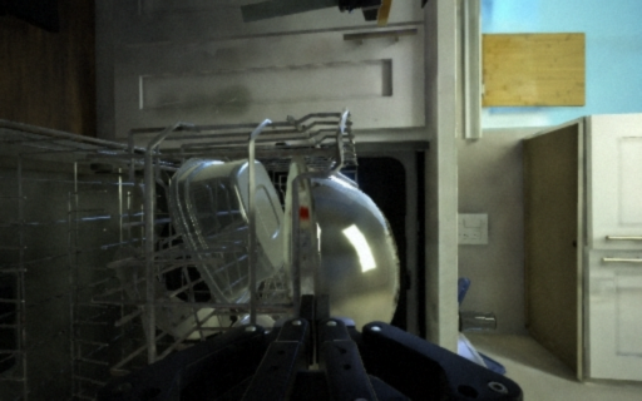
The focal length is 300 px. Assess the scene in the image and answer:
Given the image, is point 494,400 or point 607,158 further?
point 607,158

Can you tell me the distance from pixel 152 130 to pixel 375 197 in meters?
1.06

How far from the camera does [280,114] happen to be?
67.6cm

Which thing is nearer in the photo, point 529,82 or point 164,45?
point 164,45

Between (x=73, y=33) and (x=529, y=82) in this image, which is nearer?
(x=73, y=33)

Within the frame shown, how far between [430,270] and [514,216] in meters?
0.76

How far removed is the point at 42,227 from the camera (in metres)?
0.54

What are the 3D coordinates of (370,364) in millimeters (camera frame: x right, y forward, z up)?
(20, 122, -67)

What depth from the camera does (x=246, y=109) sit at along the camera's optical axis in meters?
0.69

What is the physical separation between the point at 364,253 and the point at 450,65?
570mm

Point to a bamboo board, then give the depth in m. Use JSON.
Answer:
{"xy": [562, 80], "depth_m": 1.230}

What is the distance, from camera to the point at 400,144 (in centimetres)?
68.0

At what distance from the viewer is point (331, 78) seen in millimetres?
669

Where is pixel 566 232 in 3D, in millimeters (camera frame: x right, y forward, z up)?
(798, 973, -104)

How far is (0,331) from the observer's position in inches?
17.96

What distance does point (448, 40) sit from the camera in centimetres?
61.2

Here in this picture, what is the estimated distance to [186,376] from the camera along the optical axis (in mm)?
100

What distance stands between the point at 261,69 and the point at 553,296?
119.4cm
